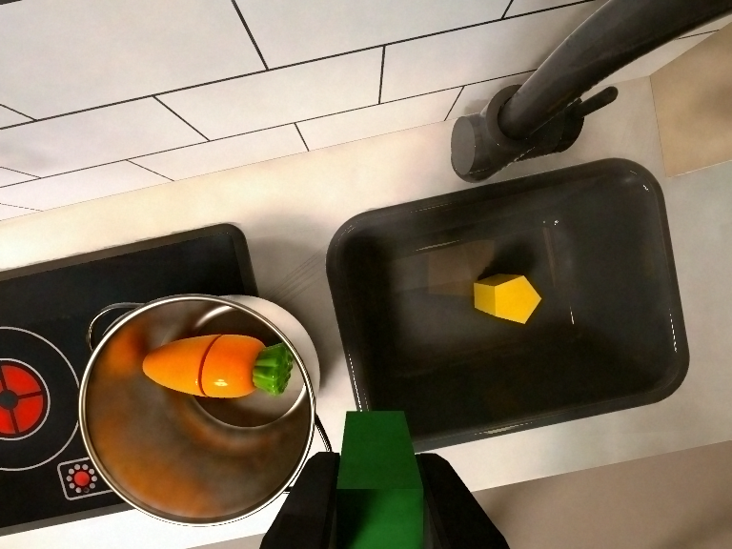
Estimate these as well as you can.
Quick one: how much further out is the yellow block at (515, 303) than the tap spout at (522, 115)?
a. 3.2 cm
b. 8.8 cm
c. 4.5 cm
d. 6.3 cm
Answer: b
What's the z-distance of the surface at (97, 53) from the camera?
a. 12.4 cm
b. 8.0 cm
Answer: b
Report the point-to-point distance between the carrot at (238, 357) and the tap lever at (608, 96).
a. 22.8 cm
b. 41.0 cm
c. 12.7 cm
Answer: a
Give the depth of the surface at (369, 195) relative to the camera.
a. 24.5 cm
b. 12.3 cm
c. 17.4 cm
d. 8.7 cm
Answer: c
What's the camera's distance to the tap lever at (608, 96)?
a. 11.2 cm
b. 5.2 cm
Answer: a
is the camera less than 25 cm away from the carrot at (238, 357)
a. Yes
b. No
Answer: a
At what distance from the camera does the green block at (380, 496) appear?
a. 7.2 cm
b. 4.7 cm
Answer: a
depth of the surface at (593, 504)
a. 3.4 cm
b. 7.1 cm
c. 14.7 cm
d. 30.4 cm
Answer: d
